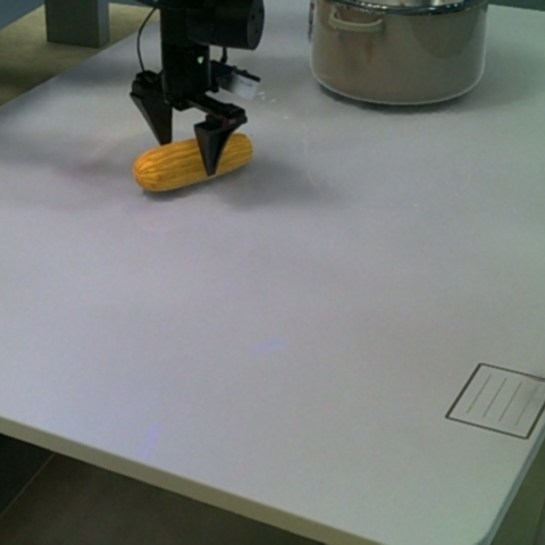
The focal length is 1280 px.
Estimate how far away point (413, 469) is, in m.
1.058
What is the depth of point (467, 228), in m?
1.448
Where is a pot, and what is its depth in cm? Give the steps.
Pixel: (336, 36)
Endpoints: (309, 52), (485, 52)
Apparent size = 485 − 309 = 176 px
True size ≈ 24.2 cm
Distance from the camera = focal length × true size / apparent size = 1280 × 24.2 / 176 = 176.0 cm
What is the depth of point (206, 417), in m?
1.130
